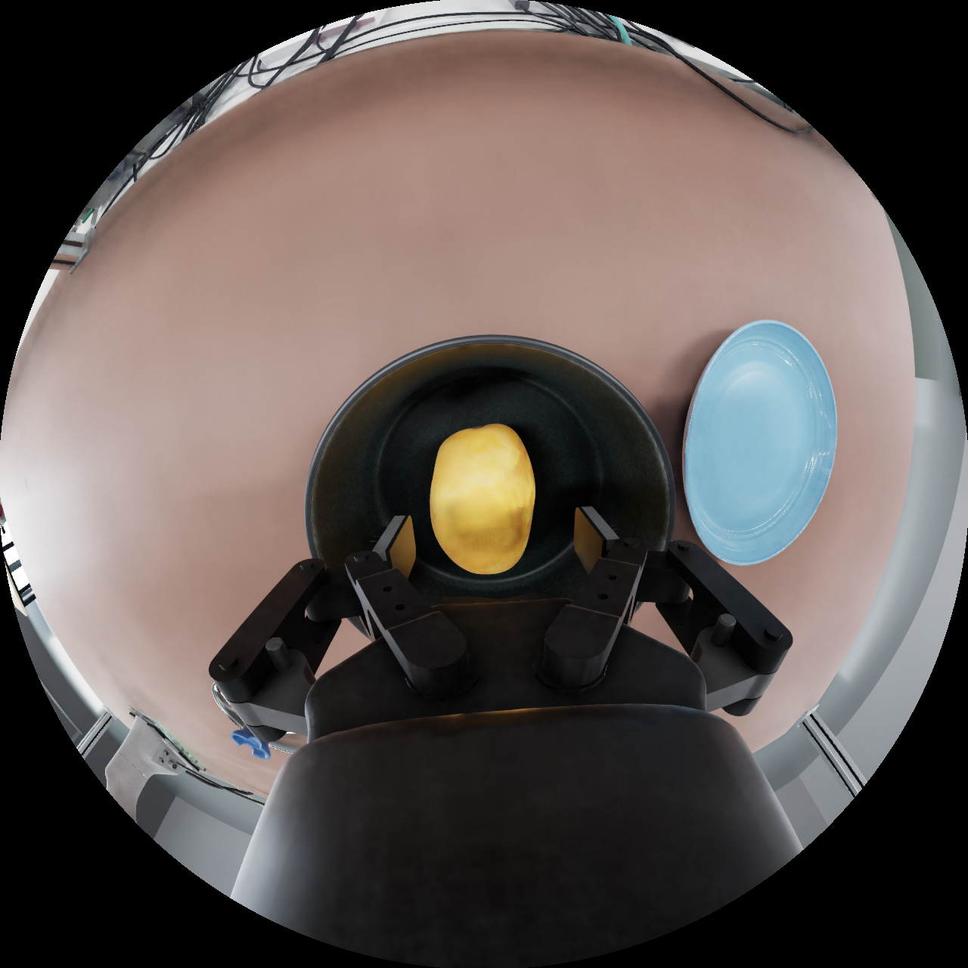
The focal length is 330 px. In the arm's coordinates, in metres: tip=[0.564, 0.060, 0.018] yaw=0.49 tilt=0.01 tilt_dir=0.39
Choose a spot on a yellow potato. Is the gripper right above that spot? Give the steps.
Yellow potato: pixel (478, 472)
Where the gripper would land: (492, 511)
Error right in the picture ≈ -0.007 m
Error up in the picture ≈ 0.021 m
Picture right, in the arm's axes = (cos(yaw), sin(yaw)) = (cos(0.49), sin(0.49)) = (0.882, 0.471)
Picture up, in the arm's axes = (-sin(yaw), cos(yaw)) = (-0.471, 0.882)
Move = error right × picture right + error up × picture up = -0.007 × (0.882, 0.471) + 0.021 × (-0.471, 0.882) = (-0.016, 0.015) m
Goal = tip + move = (0.564, 0.060) + (-0.016, 0.015) = (0.548, 0.075) m
Length of the move = √((-0.016)² + 0.015²) = 0.022 m
Lined up (within 0.02 m)? 0.022 ≥ 0.02, so no
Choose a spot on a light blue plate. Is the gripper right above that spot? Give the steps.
Light blue plate: pixel (757, 380)
Where the gripper would land: (492, 511)
Error right in the picture ≈ 0.217 m
Error up in the picture ≈ 0.077 m
Picture right, in the arm's axes = (cos(yaw), sin(yaw)) = (cos(0.49), sin(0.49)) = (0.882, 0.471)
Picture up, in the arm's axes = (-sin(yaw), cos(yaw)) = (-0.471, 0.882)
Move = error right × picture right + error up × picture up = 0.217 × (0.882, 0.471) + 0.077 × (-0.471, 0.882) = (0.155, 0.170) m
Goal = tip + move = (0.564, 0.060) + (0.155, 0.170) = (0.719, 0.230) m
Length of the move = √(0.155² + 0.170²) = 0.230 m
Lined up (within 0.02 m)? 0.230 ≥ 0.02, so no
